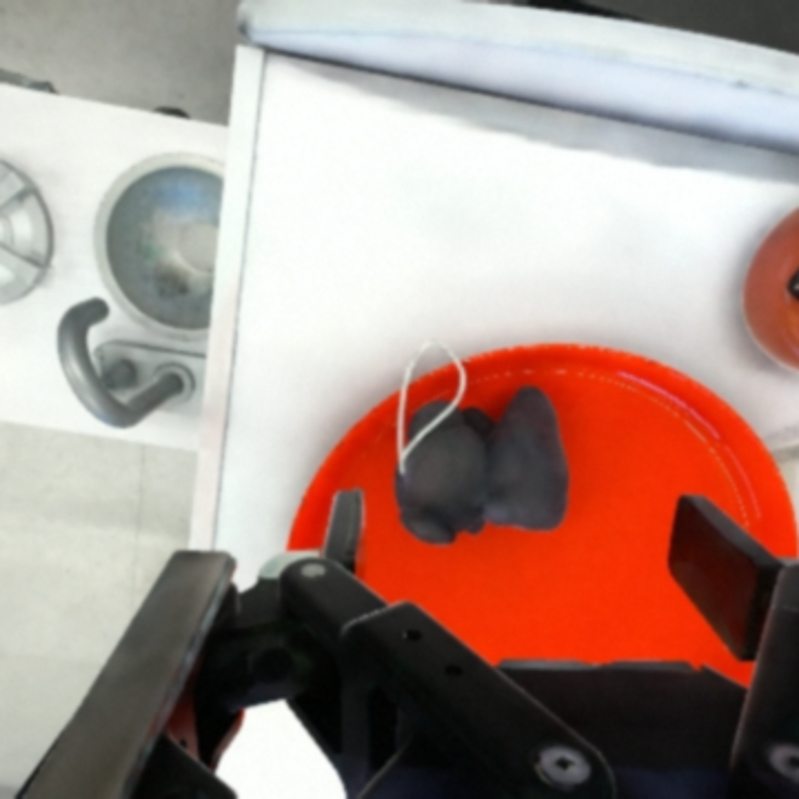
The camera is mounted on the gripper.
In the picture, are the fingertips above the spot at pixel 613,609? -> yes
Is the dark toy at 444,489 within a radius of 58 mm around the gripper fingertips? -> yes
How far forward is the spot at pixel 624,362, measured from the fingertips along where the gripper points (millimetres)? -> roughly 51 mm
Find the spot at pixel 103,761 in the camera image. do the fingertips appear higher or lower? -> higher
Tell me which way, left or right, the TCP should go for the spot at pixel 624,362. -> right
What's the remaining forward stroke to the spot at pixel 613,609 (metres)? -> roughly 0.059 m
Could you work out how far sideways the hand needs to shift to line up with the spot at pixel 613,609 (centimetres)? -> right by 5.3 cm
